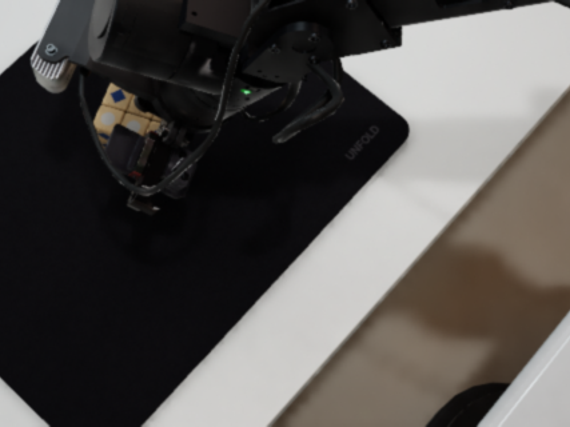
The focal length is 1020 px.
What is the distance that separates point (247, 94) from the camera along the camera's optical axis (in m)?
0.584

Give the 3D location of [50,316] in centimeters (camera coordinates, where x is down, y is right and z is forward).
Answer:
(7.8, -17.7, 76.7)

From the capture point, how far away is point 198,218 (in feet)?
2.607

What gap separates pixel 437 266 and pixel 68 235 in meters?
0.885

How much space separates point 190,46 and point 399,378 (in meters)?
1.047

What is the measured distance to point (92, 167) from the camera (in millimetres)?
807

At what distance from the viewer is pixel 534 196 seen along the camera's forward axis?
63.55 inches

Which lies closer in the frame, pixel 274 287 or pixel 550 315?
pixel 274 287

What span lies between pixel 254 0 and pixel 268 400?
33.8cm

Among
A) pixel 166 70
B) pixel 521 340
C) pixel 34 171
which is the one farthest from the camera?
pixel 521 340

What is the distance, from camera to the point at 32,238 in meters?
0.787

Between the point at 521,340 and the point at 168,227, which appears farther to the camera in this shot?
the point at 521,340

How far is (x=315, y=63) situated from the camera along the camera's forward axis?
539mm

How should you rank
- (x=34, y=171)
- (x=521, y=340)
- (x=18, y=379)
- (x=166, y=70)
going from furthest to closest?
(x=521, y=340) > (x=34, y=171) > (x=18, y=379) > (x=166, y=70)

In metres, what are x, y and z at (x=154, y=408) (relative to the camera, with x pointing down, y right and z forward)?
(0.143, -0.096, 0.746)

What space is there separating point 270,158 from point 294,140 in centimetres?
2.5

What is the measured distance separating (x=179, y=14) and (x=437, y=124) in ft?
1.118

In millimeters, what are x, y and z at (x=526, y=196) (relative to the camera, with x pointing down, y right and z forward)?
(-27, 385, 1614)

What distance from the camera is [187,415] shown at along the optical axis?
0.749m

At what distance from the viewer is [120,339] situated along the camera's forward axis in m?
0.762

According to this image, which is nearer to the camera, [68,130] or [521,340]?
[68,130]

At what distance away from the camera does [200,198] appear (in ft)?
2.625

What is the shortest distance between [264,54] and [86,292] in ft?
1.027
